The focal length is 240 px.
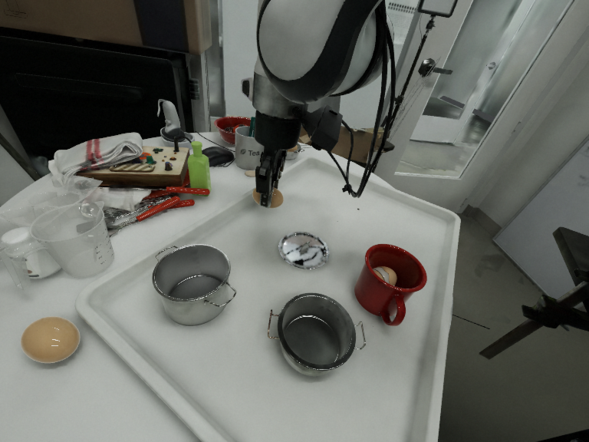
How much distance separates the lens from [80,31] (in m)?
0.793

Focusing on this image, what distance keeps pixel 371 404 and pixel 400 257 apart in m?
0.209

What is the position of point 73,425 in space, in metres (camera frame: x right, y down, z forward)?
(-0.224, 0.207, 0.248)

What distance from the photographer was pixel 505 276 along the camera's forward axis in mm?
1590

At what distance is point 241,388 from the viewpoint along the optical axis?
0.946ft

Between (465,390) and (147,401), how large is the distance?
1253 mm

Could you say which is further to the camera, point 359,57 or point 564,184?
point 564,184

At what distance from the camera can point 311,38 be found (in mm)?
198

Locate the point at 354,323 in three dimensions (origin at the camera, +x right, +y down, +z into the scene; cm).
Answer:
(9.2, 15.7, 37.4)

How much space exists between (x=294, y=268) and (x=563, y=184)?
6.380ft

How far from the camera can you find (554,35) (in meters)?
1.335

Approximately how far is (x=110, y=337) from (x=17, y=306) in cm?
16.2

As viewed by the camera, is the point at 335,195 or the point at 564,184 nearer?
the point at 335,195

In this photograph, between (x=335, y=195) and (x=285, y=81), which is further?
(x=335, y=195)

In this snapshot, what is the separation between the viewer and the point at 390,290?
34.3 cm

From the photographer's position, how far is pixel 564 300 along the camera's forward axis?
1.153ft

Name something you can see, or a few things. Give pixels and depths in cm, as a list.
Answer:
- egg (54,347): 26.5 cm
- white red striped towel (114,151): 50.3 cm
- steel pot (205,287): 38.4 cm
- red mug (409,268): 39.5 cm
- clear measuring jug (69,239): 31.7 cm
- metal pot (309,336): 34.7 cm

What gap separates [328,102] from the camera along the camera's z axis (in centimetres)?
128.8
